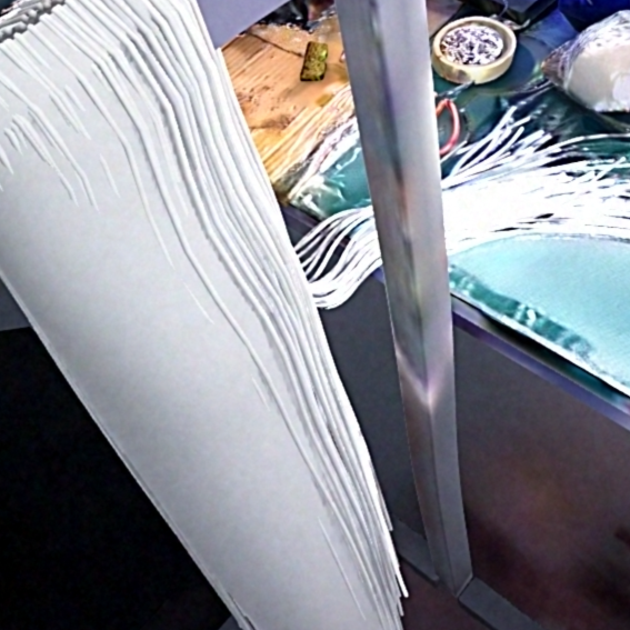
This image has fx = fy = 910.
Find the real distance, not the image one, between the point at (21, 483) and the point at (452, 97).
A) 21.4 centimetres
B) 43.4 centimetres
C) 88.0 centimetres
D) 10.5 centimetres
C

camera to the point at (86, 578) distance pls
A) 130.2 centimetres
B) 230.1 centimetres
A

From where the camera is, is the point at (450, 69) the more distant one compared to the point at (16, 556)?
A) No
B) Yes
A

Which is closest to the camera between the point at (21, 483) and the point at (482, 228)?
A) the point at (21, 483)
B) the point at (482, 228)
B

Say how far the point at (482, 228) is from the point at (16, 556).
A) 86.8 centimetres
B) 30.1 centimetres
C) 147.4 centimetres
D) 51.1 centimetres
A

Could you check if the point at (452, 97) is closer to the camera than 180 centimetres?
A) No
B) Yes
B

